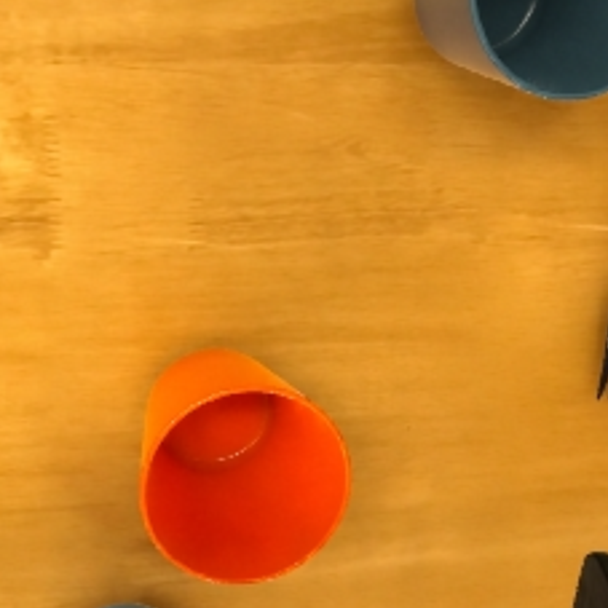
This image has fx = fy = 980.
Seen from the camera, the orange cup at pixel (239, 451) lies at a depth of 43 cm.
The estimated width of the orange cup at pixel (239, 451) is 8 cm.
